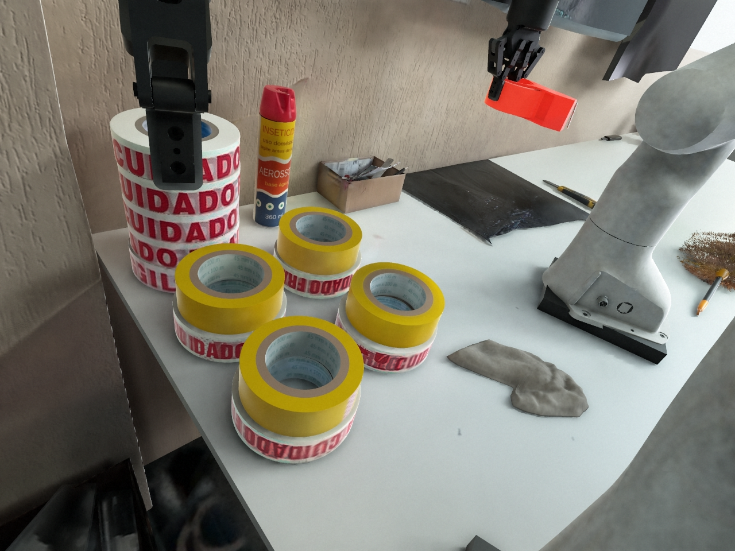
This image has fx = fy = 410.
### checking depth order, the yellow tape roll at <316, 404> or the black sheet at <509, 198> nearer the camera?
The yellow tape roll, by the look of it.

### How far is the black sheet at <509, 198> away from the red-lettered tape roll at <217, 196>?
It's about 81.9 centimeters.

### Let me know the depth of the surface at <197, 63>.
About 15.3 centimeters.

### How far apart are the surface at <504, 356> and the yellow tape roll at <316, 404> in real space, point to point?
Somewhere around 32.0 centimeters.

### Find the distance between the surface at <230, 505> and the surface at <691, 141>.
Somewhere around 120.0 centimeters.

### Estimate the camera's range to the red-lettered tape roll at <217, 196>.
Roughly 52.2 centimeters.

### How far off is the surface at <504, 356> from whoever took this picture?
It's about 59.7 centimeters away.

